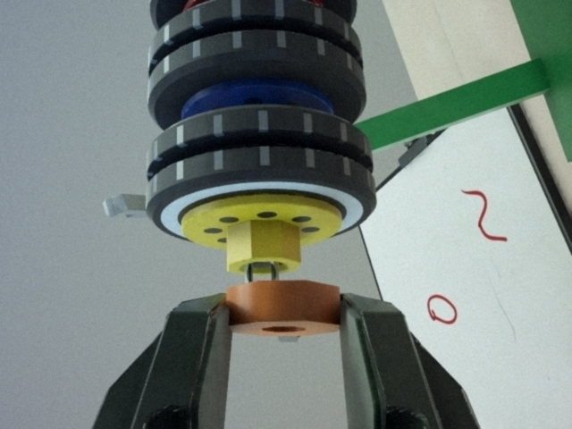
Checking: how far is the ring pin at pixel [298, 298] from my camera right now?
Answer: 12.3 cm
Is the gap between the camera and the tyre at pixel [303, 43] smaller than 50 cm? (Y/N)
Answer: Y
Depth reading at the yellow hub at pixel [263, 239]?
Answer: 18.8 cm
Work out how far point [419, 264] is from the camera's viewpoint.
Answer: 51.1 cm
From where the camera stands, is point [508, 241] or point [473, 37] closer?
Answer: point [508, 241]
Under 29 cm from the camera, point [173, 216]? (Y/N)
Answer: Y
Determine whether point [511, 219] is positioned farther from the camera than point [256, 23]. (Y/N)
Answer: Y
